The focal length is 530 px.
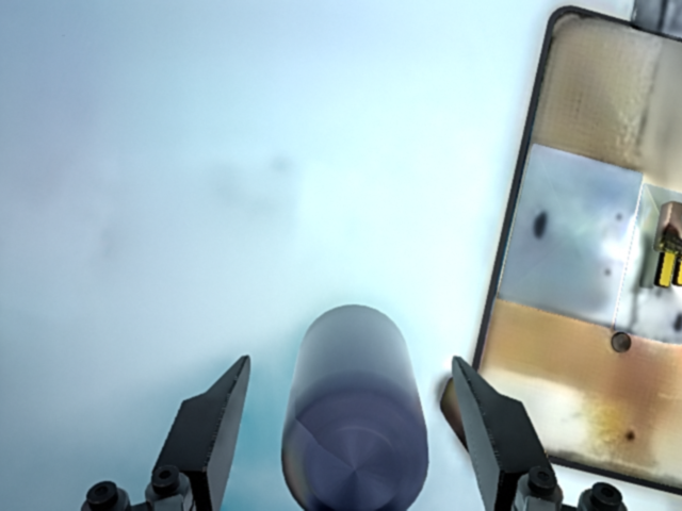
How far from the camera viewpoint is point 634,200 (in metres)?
0.22

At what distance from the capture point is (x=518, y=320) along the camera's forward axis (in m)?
0.21

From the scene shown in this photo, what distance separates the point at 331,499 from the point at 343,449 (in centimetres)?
1.2

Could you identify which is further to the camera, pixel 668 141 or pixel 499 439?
pixel 668 141

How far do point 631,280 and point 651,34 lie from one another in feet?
0.35

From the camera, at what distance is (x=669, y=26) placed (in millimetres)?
227

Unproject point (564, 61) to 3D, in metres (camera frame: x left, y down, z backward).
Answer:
(-0.095, -0.083, -0.224)

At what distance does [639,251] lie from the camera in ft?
0.72

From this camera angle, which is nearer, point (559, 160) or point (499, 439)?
point (499, 439)

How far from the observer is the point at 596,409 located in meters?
0.21

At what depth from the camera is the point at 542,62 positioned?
225 millimetres

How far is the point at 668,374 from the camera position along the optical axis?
21.5cm

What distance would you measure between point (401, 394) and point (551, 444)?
11.7cm

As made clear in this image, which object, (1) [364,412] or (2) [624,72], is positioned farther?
(2) [624,72]

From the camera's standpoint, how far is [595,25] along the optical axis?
0.743ft

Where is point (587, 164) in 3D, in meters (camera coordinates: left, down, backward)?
(-0.103, -0.038, -0.221)

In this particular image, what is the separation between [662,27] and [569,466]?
0.622 feet
